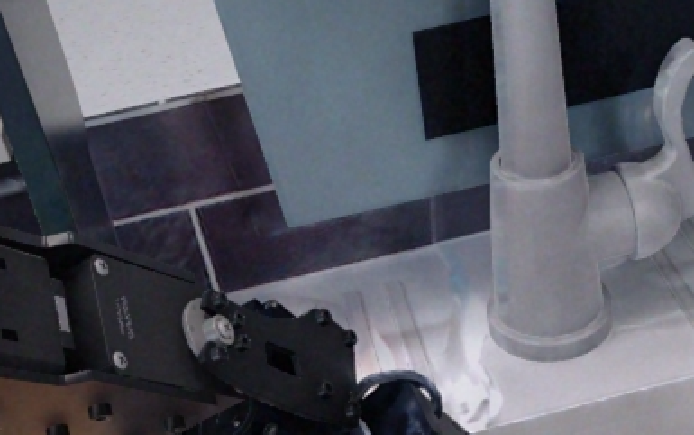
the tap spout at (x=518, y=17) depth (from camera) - 40.9 centimeters
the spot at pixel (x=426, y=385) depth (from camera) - 33.9 centimeters
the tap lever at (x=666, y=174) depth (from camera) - 45.7 centimeters
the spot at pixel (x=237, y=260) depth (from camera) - 53.4 centimeters
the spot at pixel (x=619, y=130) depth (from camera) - 48.7 centimeters
